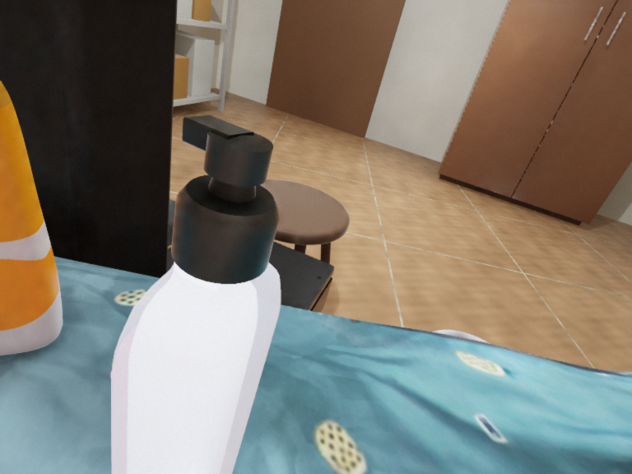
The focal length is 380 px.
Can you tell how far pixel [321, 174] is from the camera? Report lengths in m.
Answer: I'd say 2.00 m.
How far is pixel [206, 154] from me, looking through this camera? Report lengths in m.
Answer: It's about 0.10 m away.
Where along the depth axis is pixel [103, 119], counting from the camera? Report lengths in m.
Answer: 0.36 m, roughly.
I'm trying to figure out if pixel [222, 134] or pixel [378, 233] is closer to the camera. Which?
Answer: That's pixel [222, 134].
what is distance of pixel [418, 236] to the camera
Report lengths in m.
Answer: I'd estimate 1.62 m.
